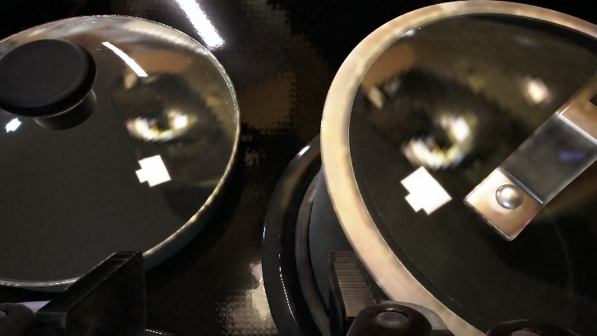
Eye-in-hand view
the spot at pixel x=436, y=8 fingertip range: 160 millimeters
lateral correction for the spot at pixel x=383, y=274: Right
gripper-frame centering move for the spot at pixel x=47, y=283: Left: 114 millimeters, then down: 38 millimeters
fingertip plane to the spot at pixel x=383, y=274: 16 millimeters
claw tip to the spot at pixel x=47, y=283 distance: 153 millimeters
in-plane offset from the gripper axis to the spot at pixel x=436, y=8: Right: 83 millimeters, then up: 100 millimeters
